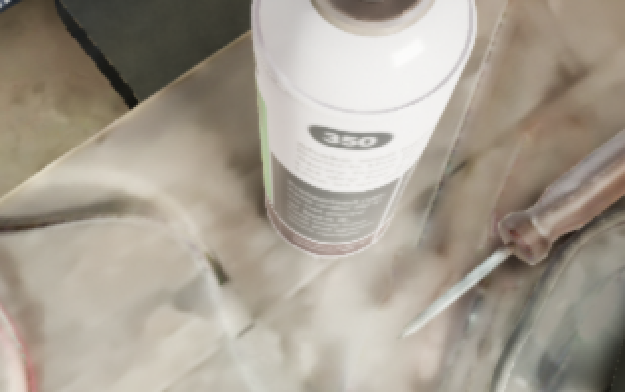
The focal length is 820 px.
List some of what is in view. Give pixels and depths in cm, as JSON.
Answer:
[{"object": "screwdriver", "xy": [594, 181], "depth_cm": 33.2}]

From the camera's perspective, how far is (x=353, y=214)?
276mm

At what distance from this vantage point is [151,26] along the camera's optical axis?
870 millimetres

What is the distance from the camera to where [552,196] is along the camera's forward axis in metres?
0.334

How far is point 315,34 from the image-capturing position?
18.3 cm

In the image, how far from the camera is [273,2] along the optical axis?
0.190 meters

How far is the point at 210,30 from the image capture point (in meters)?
0.871

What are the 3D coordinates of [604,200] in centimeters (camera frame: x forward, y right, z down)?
(33.4, 11.8, 0.2)

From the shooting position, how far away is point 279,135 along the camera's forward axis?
22.9 cm

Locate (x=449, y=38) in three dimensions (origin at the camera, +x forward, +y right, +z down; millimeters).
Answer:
(188, 32, -36)

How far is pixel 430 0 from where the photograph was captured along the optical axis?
0.178 m

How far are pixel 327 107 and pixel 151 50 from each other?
27.76 inches
